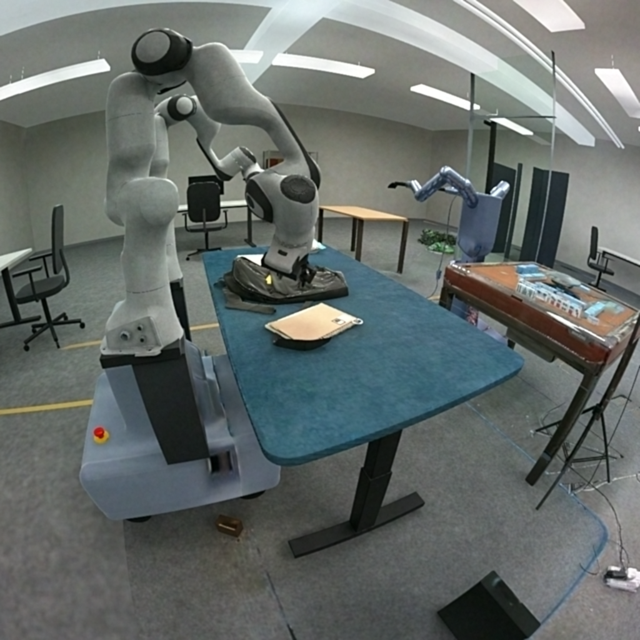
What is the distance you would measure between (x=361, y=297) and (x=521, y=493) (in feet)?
3.891

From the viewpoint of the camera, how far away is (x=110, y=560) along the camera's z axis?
756mm

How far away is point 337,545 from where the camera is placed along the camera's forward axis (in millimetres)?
969

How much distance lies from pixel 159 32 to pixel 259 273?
84.8 cm

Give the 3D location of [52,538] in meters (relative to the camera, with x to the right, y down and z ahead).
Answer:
(-1.088, 0.889, 0.740)

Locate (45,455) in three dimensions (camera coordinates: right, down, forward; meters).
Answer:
(-1.417, 0.700, 1.101)

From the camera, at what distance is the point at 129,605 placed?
62.2 centimetres

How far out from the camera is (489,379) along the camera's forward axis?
2.131 feet

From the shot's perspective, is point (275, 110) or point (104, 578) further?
point (104, 578)

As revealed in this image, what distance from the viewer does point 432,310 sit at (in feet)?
3.267

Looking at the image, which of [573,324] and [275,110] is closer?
[275,110]

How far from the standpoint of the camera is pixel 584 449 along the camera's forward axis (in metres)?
1.284

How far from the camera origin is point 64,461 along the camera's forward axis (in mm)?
1106

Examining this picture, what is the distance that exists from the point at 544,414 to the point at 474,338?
1.331 m

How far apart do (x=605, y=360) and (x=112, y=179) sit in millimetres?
1589

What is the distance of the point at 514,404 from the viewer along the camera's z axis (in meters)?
1.697

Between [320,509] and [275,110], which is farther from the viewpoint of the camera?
[320,509]
